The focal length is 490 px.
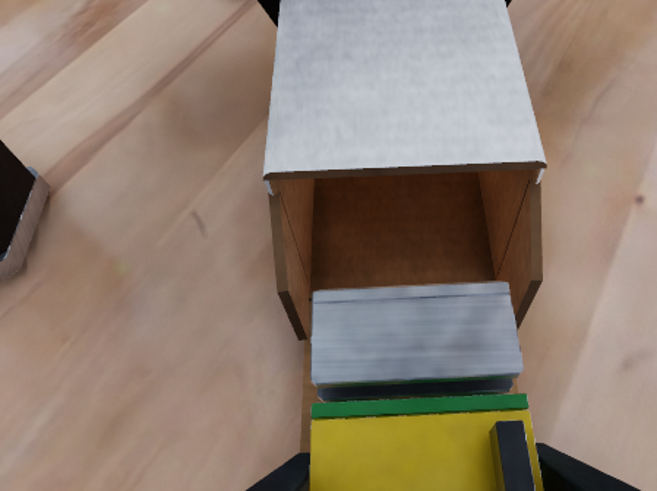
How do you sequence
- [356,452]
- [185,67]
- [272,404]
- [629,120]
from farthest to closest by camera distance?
[185,67]
[629,120]
[272,404]
[356,452]

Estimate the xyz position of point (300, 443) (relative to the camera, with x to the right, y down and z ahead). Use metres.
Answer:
(-0.007, 0.054, 0.127)

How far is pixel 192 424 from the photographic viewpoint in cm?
13.7

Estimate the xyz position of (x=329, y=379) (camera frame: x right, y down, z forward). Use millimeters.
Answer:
(1, 26, 93)

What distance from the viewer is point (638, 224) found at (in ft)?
0.519

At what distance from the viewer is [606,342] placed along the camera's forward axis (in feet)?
0.443

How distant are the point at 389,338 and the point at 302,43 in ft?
0.272

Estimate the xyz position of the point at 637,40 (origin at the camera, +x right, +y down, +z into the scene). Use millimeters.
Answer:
(135, -88, 213)

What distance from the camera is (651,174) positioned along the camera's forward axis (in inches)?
6.68

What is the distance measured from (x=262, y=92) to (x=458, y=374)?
160mm

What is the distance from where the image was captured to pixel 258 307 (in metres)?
0.157

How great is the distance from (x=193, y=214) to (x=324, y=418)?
0.110 m

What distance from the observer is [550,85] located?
7.95 inches

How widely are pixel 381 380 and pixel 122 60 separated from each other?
0.203 meters

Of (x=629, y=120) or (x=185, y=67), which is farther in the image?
(x=185, y=67)

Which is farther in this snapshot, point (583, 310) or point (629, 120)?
point (629, 120)

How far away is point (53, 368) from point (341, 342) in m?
0.102

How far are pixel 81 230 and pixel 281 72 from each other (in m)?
0.098

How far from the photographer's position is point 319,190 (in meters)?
0.178

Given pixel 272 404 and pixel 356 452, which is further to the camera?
pixel 272 404

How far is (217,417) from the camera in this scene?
5.41 inches

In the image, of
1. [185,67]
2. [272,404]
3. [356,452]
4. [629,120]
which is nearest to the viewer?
[356,452]

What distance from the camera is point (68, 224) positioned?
18.6 centimetres
